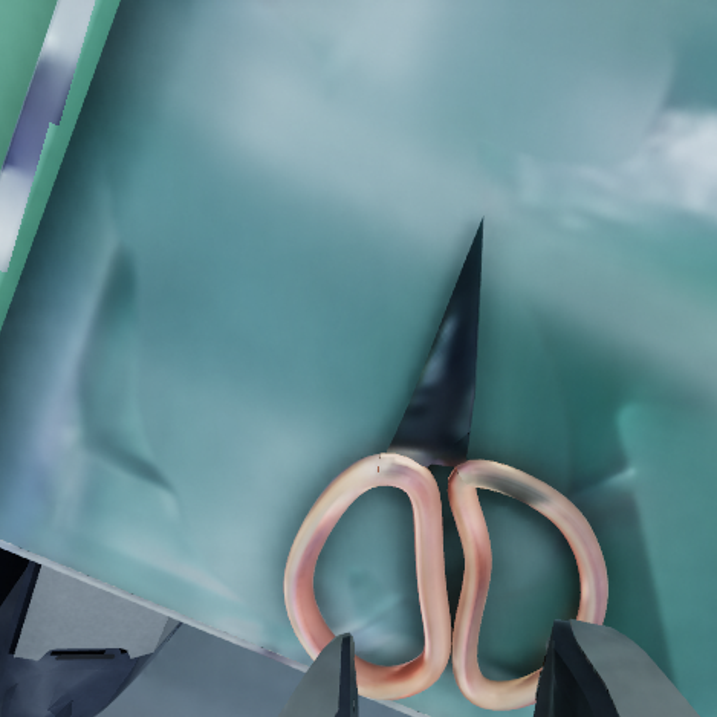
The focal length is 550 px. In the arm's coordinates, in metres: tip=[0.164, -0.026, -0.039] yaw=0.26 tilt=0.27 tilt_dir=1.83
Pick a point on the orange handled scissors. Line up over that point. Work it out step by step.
Orange handled scissors: pixel (436, 413)
Where the gripper would land: (438, 533)
Error right in the image ~ 0.000 m
Error up in the image ~ 0.031 m
Image right, in the arm's axes = (cos(yaw), sin(yaw)) = (cos(0.26), sin(0.26)) = (0.966, 0.257)
Image up, in the arm's axes = (-sin(yaw), cos(yaw)) = (-0.257, 0.966)
Move = error right * image right + error up * image up = 0.000 * (0.966, 0.257) + 0.031 * (-0.257, 0.966) = (-0.008, 0.030) m
Target = tip + move = (0.164, -0.026) + (-0.008, 0.030) = (0.156, 0.004) m
Length of the move = sqrt((-0.008)**2 + 0.030**2) = 0.031 m
Already lined up (within 0.02 m)? 0.031 >= 0.02, so no
